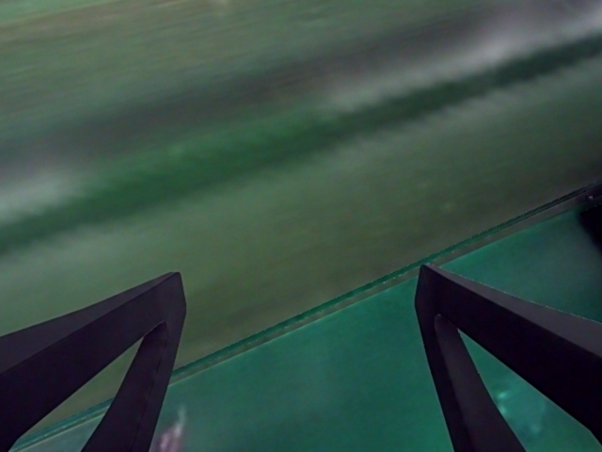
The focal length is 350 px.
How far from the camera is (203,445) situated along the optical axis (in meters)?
0.164

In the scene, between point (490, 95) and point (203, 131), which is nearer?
point (203, 131)

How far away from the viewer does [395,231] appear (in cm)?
20.9

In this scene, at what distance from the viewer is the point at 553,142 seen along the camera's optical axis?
0.240 meters

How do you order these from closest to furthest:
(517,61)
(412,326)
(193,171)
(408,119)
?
(412,326) → (193,171) → (408,119) → (517,61)

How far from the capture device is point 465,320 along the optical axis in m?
0.073

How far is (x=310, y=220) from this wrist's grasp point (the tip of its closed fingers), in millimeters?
106

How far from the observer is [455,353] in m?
0.084

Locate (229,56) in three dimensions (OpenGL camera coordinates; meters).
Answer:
(-0.049, 0.115, -0.241)

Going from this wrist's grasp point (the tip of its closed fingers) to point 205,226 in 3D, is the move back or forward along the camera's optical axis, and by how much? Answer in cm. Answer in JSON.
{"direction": "forward", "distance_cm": 9.8}

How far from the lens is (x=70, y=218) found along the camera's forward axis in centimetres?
19.5

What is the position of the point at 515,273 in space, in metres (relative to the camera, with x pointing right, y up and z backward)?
(0.124, -0.028, -0.205)

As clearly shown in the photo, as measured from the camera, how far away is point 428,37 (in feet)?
0.862

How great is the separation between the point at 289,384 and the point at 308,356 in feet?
0.054

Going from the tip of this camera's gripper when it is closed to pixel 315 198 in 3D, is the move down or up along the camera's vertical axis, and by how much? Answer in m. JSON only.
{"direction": "up", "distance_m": 0.034}

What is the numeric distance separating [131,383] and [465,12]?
1.064ft

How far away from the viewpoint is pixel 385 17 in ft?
0.872

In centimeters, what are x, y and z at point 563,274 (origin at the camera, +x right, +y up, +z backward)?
(15.4, -2.8, -20.8)

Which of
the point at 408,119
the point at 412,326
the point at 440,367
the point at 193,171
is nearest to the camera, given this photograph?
the point at 440,367

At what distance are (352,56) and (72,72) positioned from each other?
18.5cm

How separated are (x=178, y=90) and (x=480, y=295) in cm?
22.1

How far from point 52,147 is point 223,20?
0.142 m

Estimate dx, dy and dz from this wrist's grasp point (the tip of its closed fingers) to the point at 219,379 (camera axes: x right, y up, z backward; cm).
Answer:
(-4.0, -5.8, -7.2)

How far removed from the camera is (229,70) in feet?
0.780

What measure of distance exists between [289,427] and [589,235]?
0.686 feet

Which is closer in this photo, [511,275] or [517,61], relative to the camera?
[511,275]

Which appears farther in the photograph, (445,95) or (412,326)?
(445,95)
